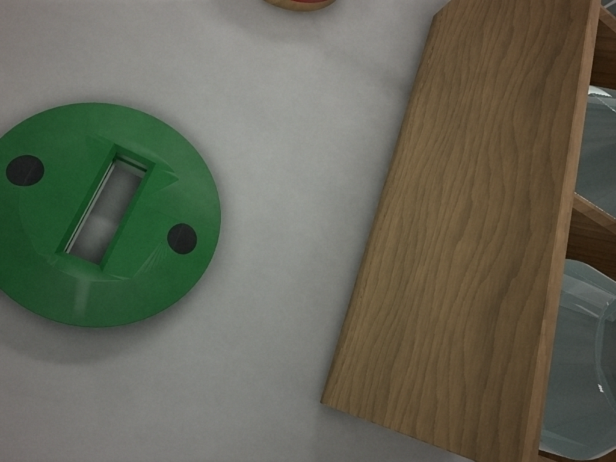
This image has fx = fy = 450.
Question: how far is the surface at (183, 234) from the green lid at pixel (135, 266) in real life
Answer: 1.6 centimetres.

Question: How far is the surface at (3, 335) from where the picture was taken?
Answer: 12.4 centimetres.

Question: How far into the scene is the surface at (328, 90), counting from the camera?
Answer: 18.3 centimetres.

Question: Tell me the distance from the viewpoint to the green lid at pixel (135, 266).
Answer: 12.5 centimetres.

